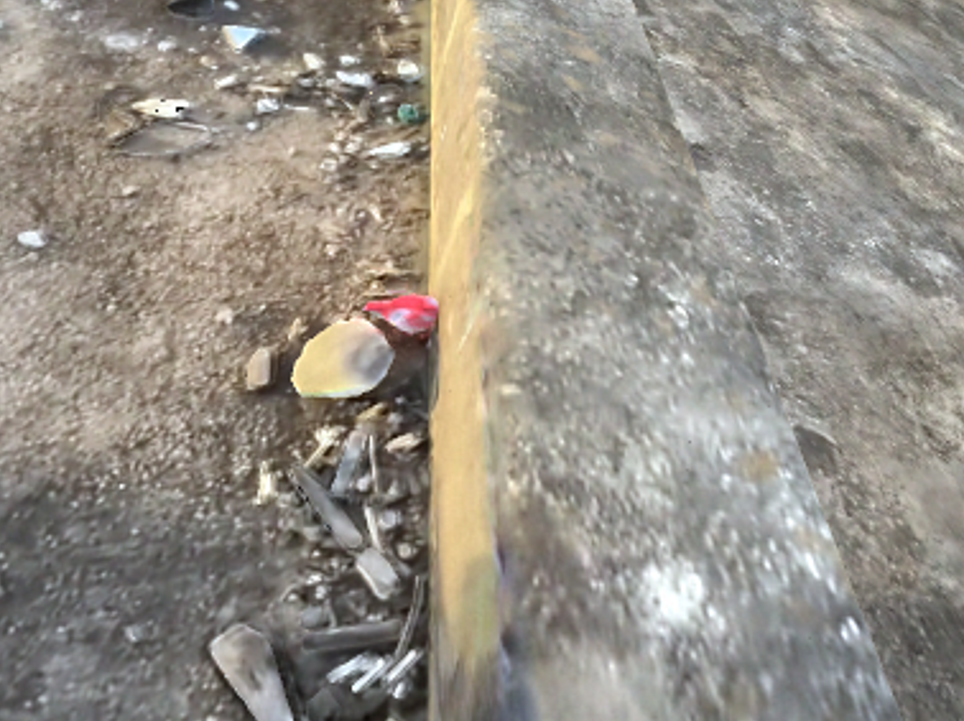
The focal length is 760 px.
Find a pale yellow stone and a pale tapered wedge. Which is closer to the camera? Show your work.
Pale yellow stone: pixel (335, 365), depth ≈ 79.2 cm
Pale tapered wedge: pixel (241, 645), depth ≈ 61.9 cm
Comparison: 61.9 < 79.2
Closer: pale tapered wedge
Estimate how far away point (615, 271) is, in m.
0.790
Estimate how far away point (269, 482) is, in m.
0.727
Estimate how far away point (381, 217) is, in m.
1.034
